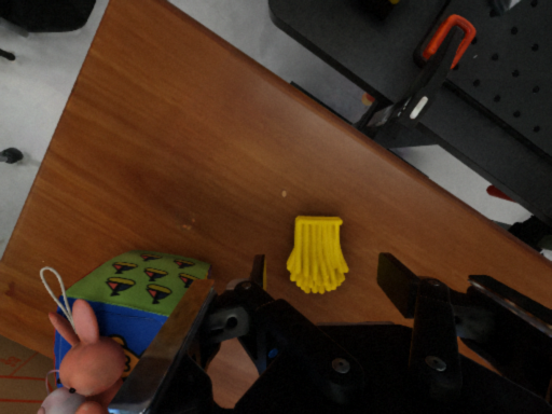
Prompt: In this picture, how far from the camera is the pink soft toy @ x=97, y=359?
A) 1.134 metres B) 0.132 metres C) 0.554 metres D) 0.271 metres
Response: B) 0.132 metres

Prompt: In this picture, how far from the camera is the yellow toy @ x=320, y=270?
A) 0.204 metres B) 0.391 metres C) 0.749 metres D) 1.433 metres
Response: A) 0.204 metres

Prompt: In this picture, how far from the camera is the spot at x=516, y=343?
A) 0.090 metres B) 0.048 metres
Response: A) 0.090 metres

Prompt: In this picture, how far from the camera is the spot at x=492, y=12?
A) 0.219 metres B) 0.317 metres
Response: A) 0.219 metres

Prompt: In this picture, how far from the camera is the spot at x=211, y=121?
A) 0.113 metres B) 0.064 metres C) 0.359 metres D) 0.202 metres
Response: D) 0.202 metres

